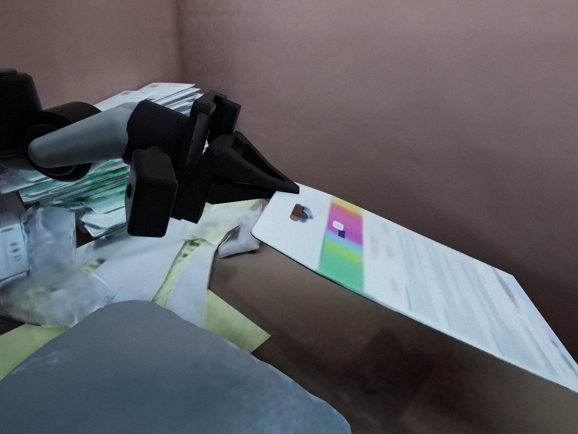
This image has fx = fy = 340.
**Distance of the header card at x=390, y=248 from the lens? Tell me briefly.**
About 281 millimetres.

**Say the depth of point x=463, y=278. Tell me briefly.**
Around 287 millimetres.

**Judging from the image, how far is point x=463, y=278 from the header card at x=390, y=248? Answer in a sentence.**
My estimate is 68 millimetres.

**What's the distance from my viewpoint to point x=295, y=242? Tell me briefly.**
Around 231 millimetres.

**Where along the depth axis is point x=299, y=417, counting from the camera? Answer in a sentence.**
It's 266 millimetres away.

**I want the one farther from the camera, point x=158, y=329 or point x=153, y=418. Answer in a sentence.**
Point x=158, y=329 is farther.

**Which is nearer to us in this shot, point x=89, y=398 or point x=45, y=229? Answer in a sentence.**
Point x=89, y=398 is closer.

